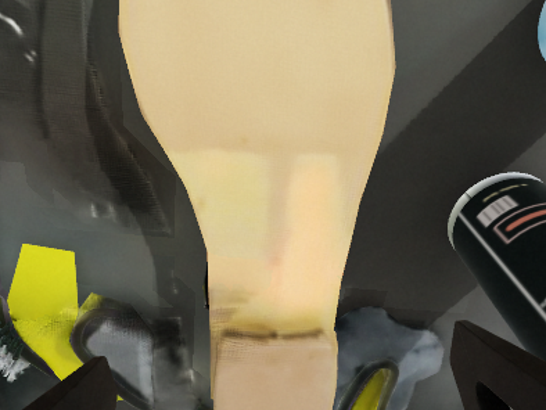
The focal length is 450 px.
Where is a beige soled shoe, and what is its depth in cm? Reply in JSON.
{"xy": [252, 111], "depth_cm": 15.6}
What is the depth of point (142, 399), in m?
0.27
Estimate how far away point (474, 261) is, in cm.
19.8
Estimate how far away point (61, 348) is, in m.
0.25
